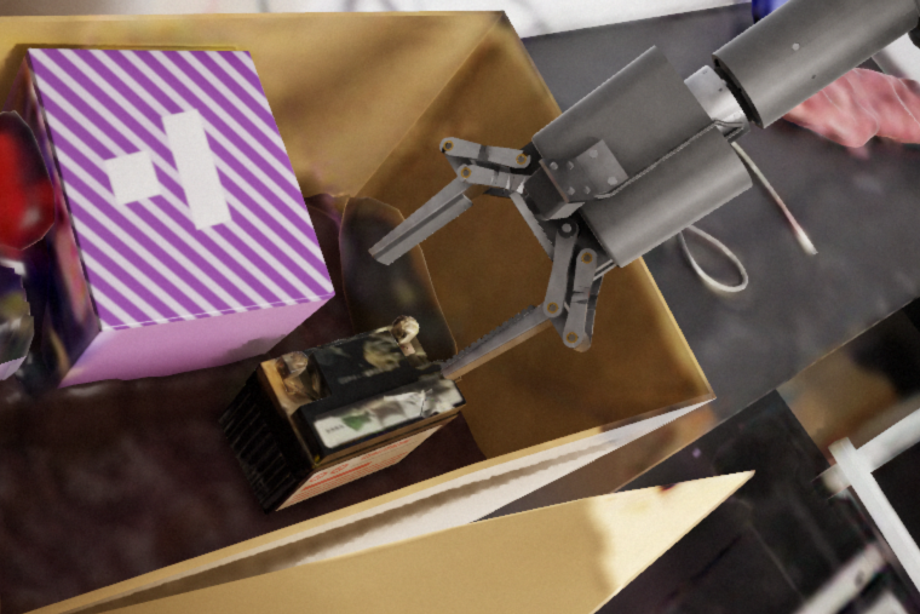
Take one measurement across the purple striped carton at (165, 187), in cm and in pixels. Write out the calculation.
True size ≈ 18.5 cm
Endpoints: (143, 49), (195, 369)
Apparent size = sqrt((195 - 143)^2 + (369 - 49)^2) = 324 px
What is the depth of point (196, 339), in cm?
59.3
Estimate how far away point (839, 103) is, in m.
1.392
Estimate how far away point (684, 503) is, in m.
0.592
